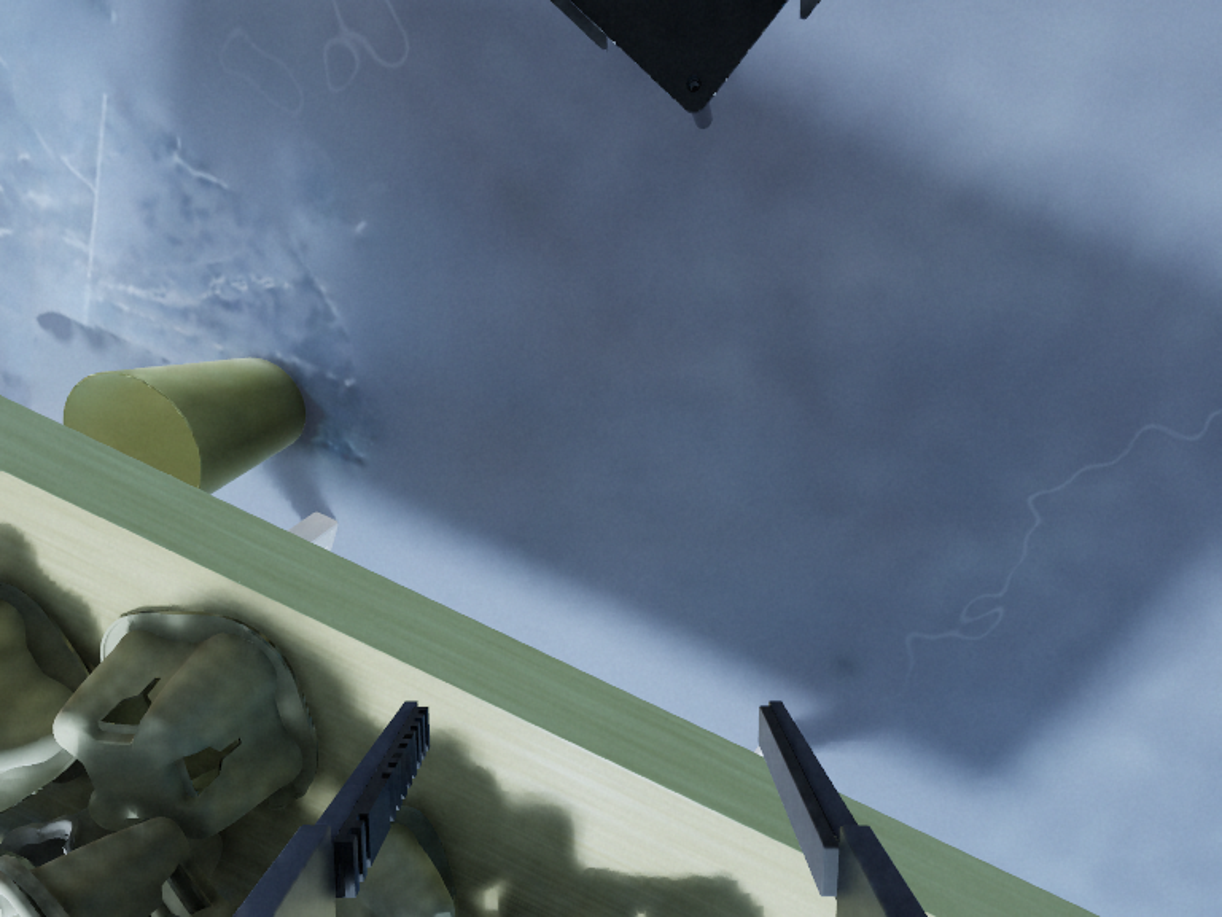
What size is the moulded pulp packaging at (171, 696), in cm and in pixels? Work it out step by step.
Real size ~ 10.6 cm
Edges: (139, 611), (222, 830)
Size in the image = sqrt((222 - 139)**2 + (830 - 611)**2) = 234 px
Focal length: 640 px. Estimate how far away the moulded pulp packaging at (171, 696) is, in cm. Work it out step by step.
Depth = focal length * real size / size in the image = 640 * 10.6 / 234 = 29.0 cm
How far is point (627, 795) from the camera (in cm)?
28.2
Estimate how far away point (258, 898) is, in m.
0.105
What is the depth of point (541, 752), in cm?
28.3
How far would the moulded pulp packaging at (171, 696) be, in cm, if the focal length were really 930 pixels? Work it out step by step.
Depth = focal length * real size / size in the image = 930 * 10.6 / 234 = 42.1 cm
